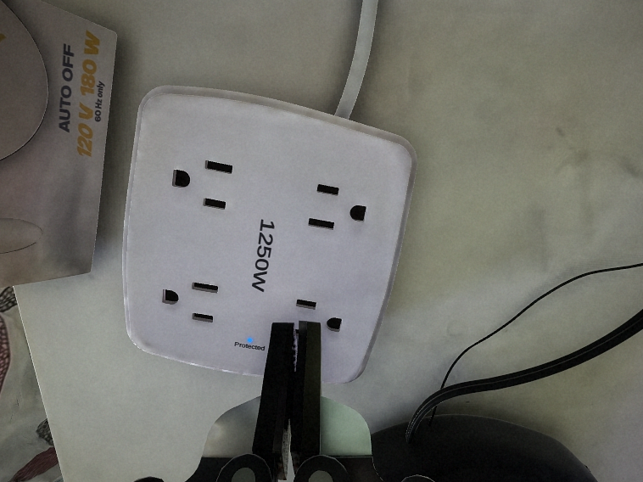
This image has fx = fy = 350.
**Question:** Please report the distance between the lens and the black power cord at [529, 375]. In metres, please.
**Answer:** About 0.149m.

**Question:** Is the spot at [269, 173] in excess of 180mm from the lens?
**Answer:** No.

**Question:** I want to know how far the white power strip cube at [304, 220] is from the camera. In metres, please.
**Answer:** About 0.123m.

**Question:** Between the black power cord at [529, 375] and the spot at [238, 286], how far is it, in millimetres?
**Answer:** About 129mm.

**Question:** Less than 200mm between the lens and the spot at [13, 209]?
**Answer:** Yes.

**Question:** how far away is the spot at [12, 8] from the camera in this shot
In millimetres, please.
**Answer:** About 108mm.

